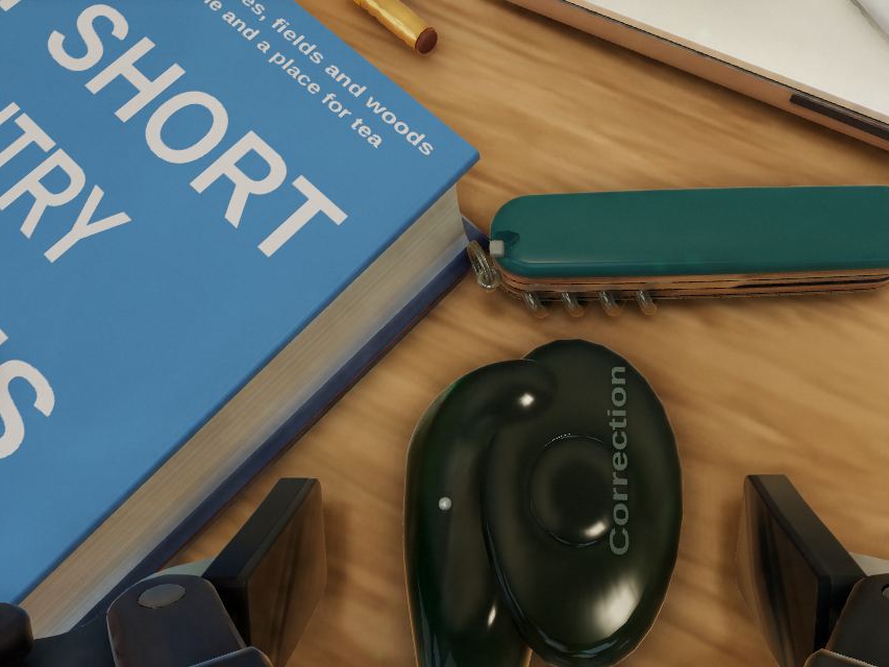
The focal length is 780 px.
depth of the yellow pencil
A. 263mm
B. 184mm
B
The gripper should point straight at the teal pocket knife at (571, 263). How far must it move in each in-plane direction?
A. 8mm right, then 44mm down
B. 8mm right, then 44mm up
B
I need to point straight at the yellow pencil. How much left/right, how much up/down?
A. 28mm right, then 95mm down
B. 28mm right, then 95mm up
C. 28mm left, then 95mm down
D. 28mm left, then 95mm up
D
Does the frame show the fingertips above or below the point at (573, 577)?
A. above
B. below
A
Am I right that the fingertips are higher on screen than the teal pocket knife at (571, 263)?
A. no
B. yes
A
